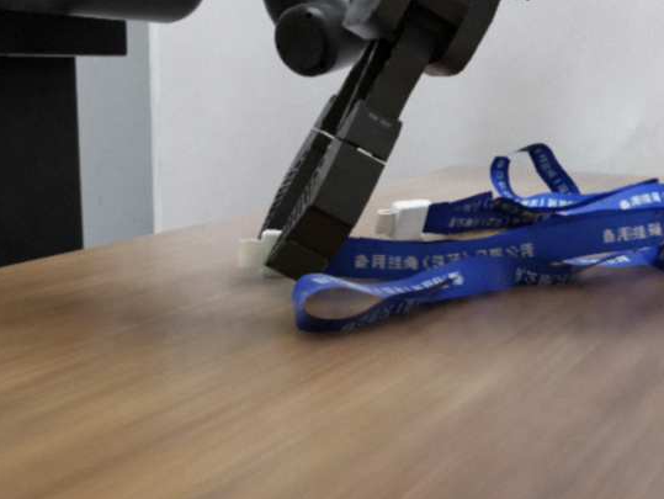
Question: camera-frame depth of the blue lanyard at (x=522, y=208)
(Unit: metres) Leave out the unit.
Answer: 0.673

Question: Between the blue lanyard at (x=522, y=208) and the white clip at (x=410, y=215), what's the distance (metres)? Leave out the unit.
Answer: 0.100

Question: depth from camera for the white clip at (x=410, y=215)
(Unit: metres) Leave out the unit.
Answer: 0.620

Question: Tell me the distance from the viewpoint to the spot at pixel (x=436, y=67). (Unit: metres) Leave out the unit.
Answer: 0.483

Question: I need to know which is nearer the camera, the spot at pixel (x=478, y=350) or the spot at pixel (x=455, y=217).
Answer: spot at pixel (x=478, y=350)

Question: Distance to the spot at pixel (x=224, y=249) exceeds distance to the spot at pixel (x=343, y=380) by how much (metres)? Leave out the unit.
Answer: 0.244

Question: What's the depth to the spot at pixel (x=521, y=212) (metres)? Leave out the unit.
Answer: 0.677

